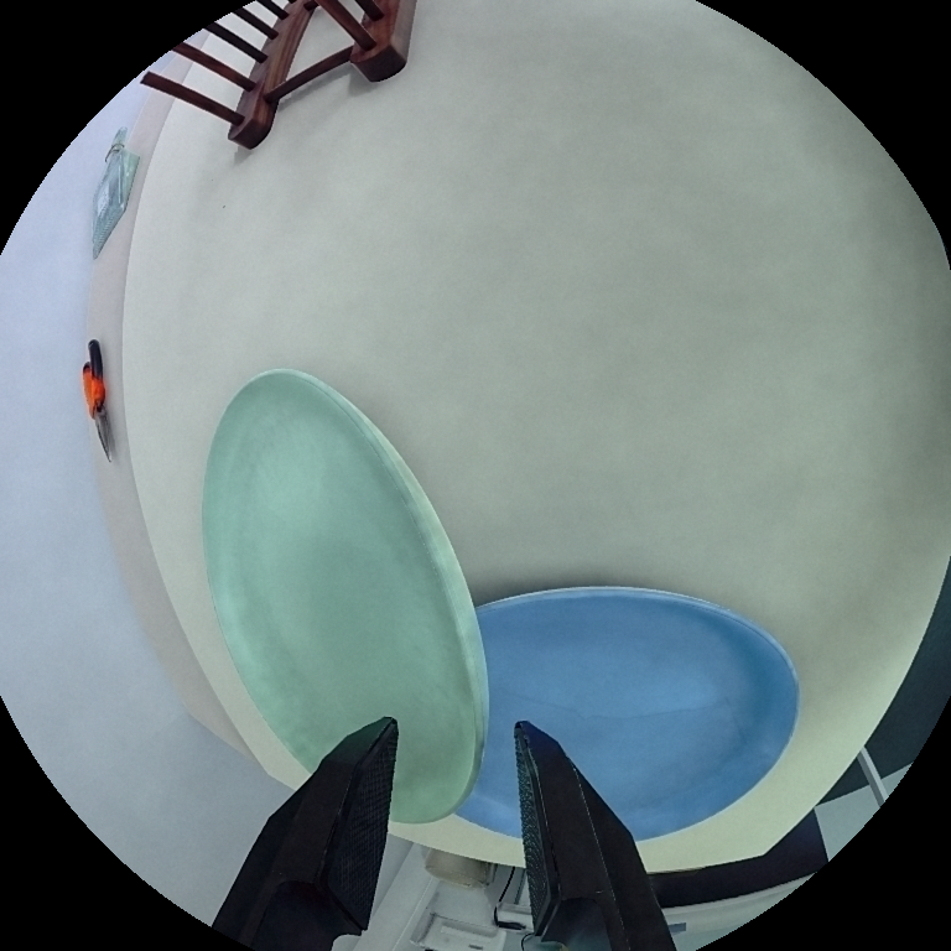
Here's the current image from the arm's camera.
the surface at (172, 625) distance from viewpoint (m) ... 0.266
the wooden dish rack at (256, 130) in-plane fingertip correction (m) ... 0.129 to the left, then 0.267 up
sideways move to the surface at (172, 625) (m) ... 0.321 to the left
horizontal and vertical end effector correction for the green plate at (307, 602) (m) ... 0.073 to the left, then 0.002 up
the surface at (243, 186) from fingertips, gripper axes (m) ... 0.138 to the left, then 0.234 up, then 0.069 forward
end effector lateral offset to the surface at (203, 671) (m) ... 0.284 to the left
the green plate at (307, 602) depth along approach from the jaw tips (m) ... 0.070
tool tip to the wooden dish rack at (256, 130) along axis (m) ... 0.050
